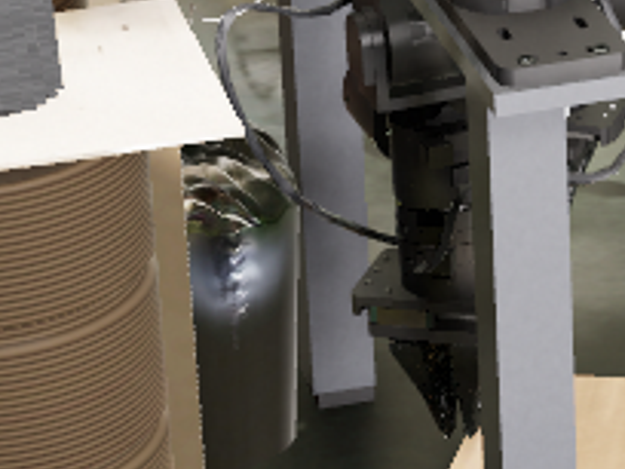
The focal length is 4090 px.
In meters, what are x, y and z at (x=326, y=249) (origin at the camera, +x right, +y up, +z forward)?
(0.009, -0.010, 2.658)

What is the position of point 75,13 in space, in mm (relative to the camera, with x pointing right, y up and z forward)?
(-125, 117, 2176)

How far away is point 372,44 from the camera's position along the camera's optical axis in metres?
2.25

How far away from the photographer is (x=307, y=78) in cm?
260.3

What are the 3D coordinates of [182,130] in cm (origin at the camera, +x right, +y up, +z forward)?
(-6.4, 5.2, 203.5)

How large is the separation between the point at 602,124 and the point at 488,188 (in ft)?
1.34

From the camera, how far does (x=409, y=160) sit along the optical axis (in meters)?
2.29

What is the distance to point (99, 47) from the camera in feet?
7.00

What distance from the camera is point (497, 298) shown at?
2.17m

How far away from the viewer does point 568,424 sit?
2.21 m

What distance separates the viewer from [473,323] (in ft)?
7.64

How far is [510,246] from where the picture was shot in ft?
7.08

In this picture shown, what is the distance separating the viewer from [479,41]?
6.760 ft
